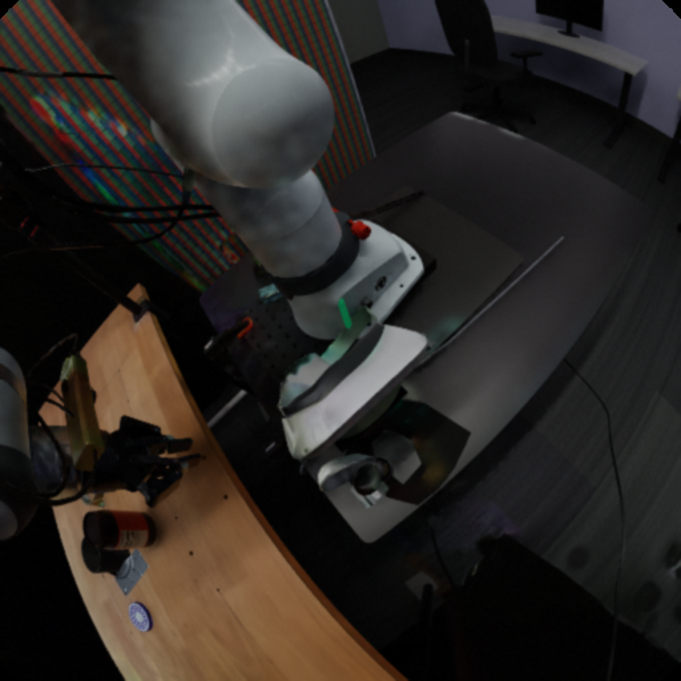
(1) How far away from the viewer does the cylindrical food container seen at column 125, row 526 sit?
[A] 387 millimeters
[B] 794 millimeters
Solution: [A]
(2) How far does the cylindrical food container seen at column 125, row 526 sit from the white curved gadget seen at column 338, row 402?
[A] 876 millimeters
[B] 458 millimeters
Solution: [B]
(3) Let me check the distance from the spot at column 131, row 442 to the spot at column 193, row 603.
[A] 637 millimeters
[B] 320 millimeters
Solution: [B]
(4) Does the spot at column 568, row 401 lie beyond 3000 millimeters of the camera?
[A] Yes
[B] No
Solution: [B]
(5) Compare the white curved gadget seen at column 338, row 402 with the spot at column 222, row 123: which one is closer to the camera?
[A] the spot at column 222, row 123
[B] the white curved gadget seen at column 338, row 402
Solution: [A]
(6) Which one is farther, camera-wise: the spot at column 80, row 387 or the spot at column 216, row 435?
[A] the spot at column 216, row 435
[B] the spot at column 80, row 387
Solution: [A]
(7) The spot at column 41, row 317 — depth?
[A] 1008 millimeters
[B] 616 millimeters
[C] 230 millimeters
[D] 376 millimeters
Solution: [B]
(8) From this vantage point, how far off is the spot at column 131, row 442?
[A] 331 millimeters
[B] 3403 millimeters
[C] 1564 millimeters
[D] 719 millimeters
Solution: [A]
